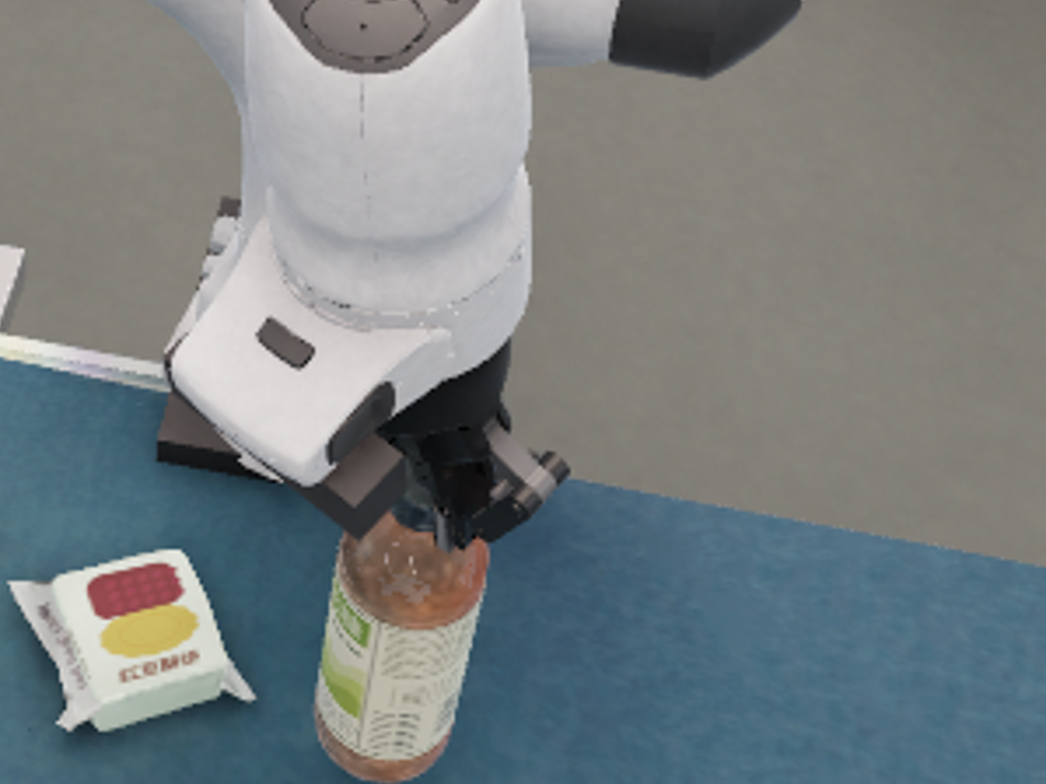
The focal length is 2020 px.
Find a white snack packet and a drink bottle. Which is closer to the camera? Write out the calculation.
White snack packet: pixel (155, 663), depth ≈ 102.1 cm
Drink bottle: pixel (397, 600), depth ≈ 84.4 cm
Comparison: 84.4 < 102.1
Closer to the camera: drink bottle
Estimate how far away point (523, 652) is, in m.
1.08
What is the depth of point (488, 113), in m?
0.59
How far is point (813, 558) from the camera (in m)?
1.14
